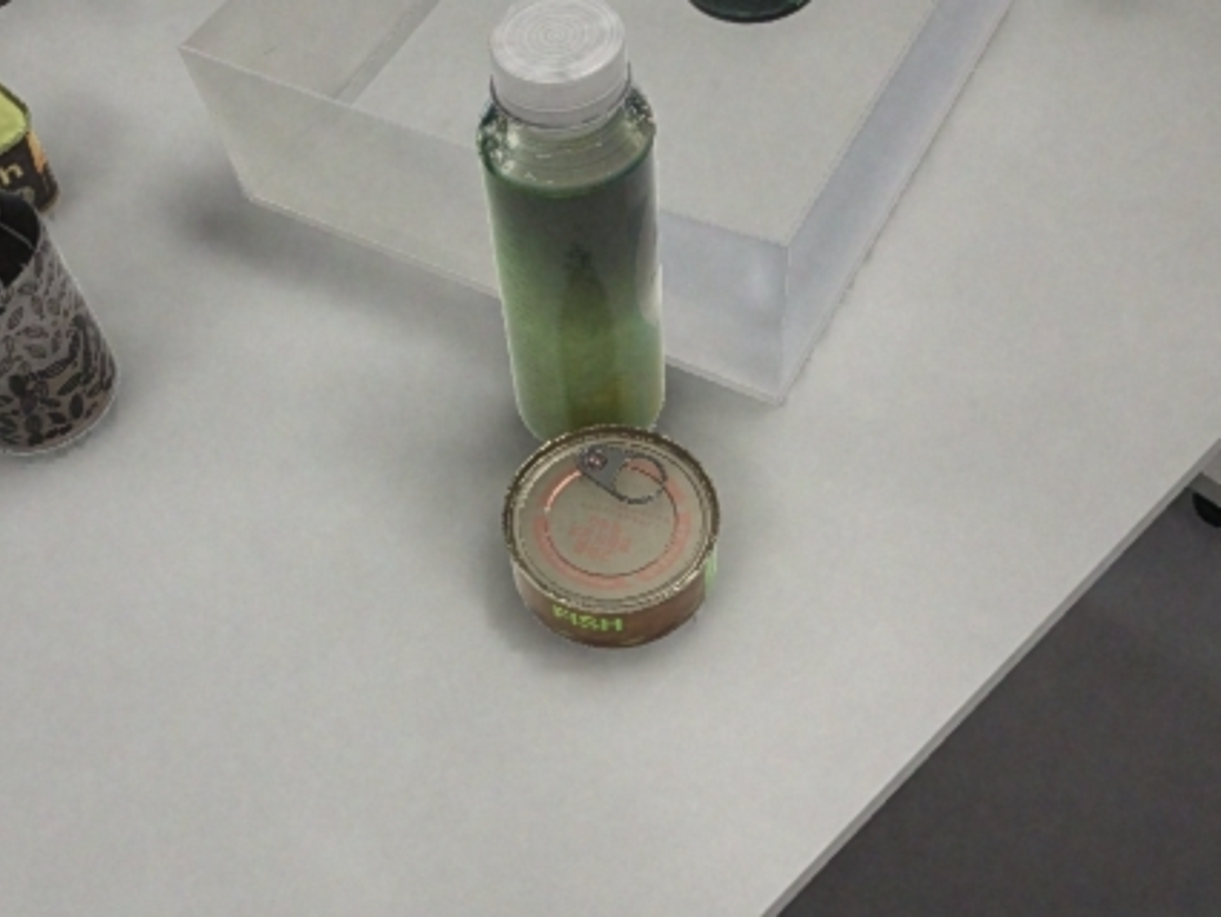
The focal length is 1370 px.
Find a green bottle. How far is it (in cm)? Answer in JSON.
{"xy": [554, 210], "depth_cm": 41.3}
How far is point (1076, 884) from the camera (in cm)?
116.7
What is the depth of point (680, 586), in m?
0.456
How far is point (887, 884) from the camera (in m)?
1.186
